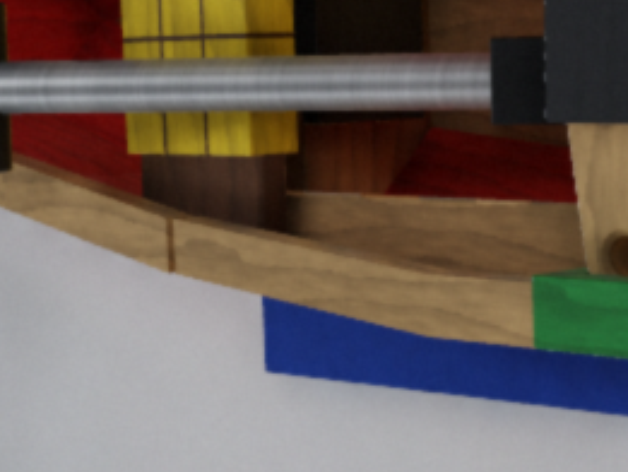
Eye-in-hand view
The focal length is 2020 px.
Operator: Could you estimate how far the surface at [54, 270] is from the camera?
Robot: 44.2 cm
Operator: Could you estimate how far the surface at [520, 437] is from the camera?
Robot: 34.3 cm
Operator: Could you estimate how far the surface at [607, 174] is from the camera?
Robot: 25.6 cm
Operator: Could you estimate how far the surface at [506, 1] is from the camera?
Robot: 32.8 cm
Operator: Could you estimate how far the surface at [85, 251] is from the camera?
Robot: 43.2 cm
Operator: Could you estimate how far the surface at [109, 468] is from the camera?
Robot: 43.3 cm
